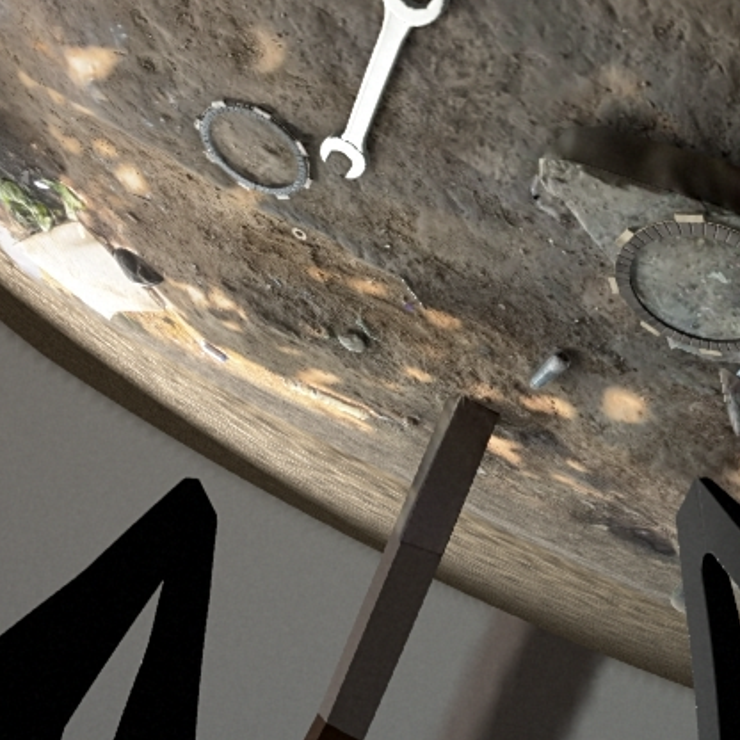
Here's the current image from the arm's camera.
How far is the brown post near <394, 598> from where the picture was taken in centimeters? About 65.6 cm
Need depth of the grey ring near <297, 150> from the camera. (Unit: centimeters) About 43.0 cm
Point <27, 251> and the silver open end wrench near <354, 141>: which is further from the camera? Point <27, 251>
State how much farther from the camera point <347, 655> is than the grey flat stone slab near <596, 160>. (Unit: centimeters) About 39.4 cm
Please report the distance between the lens and point <703, 189>. (Unit: centimeters) About 23.5 cm
Point <86, 635> vs point <160, 669>: is the first one farther from the camera? True or false? False
how far apart point <86, 635> and the silver open end wrench near <354, 141>
(Unit: centimeters) About 39.3 cm
Let me know the depth of point <707, 733>. (Unit: centimeters) About 7.2 cm
